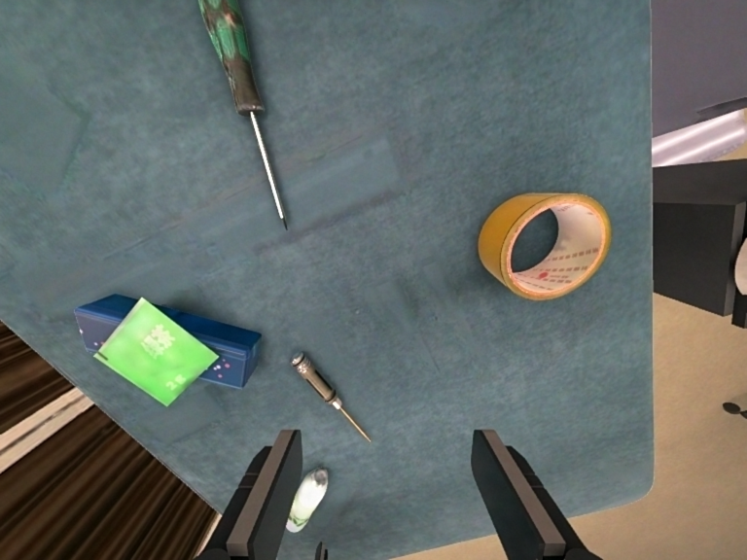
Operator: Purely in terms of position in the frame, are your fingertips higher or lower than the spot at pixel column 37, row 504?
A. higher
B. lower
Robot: A
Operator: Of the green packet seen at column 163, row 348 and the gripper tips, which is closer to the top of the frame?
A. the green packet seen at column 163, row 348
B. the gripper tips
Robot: A
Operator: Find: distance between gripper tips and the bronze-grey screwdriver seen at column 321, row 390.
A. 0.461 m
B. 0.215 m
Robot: B
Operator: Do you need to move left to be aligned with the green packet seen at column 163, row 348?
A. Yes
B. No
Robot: A
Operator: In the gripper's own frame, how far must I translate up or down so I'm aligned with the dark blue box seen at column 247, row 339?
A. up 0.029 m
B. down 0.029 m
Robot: B
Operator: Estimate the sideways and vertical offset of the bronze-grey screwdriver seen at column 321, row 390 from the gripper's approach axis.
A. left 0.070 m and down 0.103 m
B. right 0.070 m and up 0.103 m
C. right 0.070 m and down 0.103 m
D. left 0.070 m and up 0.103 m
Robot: A
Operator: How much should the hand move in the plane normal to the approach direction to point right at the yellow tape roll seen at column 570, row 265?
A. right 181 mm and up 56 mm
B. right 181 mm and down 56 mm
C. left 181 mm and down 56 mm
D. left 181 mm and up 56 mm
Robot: A
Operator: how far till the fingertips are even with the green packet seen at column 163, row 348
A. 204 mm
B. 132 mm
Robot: B
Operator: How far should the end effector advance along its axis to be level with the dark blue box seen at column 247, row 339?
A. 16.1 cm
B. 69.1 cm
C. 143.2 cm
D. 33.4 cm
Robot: A
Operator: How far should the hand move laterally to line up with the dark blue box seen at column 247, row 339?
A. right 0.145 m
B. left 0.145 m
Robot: B
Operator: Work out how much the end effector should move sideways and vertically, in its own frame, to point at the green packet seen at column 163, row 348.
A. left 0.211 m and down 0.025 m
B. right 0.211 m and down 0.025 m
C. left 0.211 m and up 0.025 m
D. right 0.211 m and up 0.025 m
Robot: A
